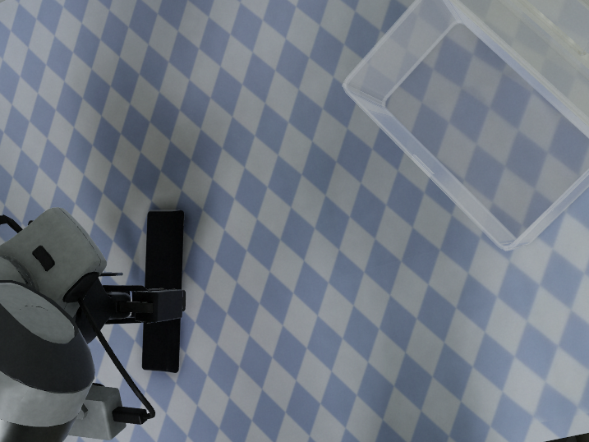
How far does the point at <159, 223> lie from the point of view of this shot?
856 millimetres

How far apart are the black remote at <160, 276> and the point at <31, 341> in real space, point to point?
331 millimetres

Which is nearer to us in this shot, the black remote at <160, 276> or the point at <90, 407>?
the point at <90, 407>

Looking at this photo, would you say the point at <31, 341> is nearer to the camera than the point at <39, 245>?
yes

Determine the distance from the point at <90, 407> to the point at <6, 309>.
144 millimetres

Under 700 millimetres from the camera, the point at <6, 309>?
yes

